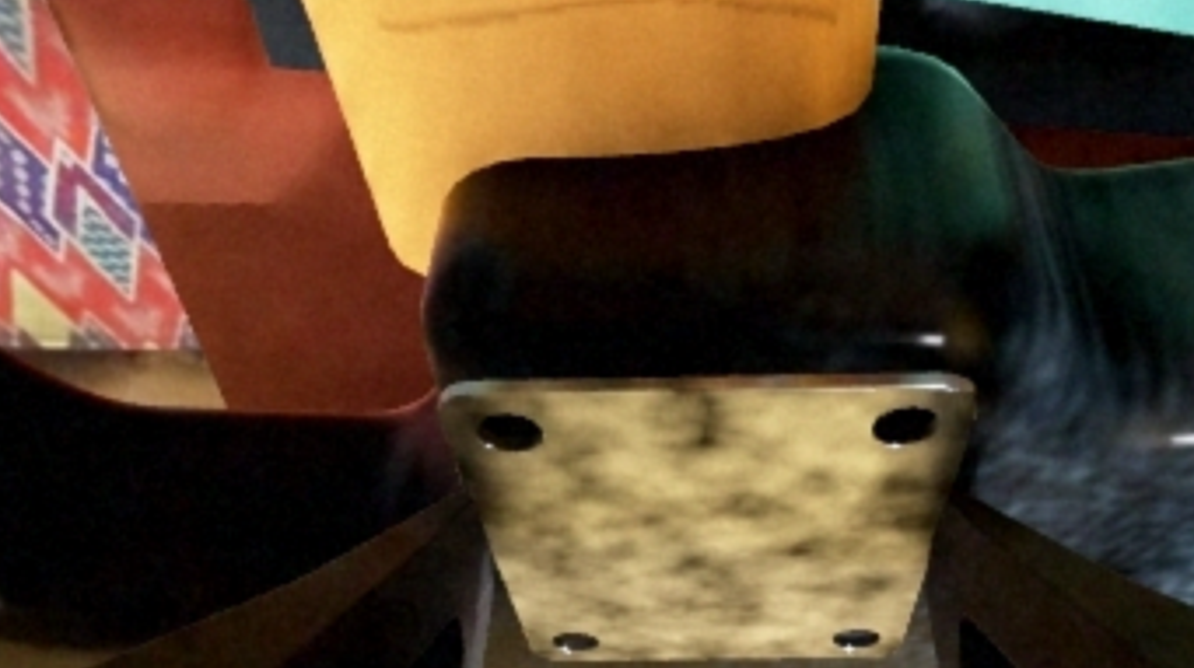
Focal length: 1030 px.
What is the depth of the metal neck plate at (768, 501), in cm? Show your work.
Real span ~ 5.0 cm
Opposite edges: (483, 521), (941, 513)
Span in the image = sqrt((941 - 483)**2 + (521 - 513)**2) = 458 px
Distance = focal length * real span / span in the image = 1030 * 5.0 / 458 = 11.2 cm
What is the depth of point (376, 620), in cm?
8.0
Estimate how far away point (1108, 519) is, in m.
0.118
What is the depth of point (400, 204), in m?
0.109
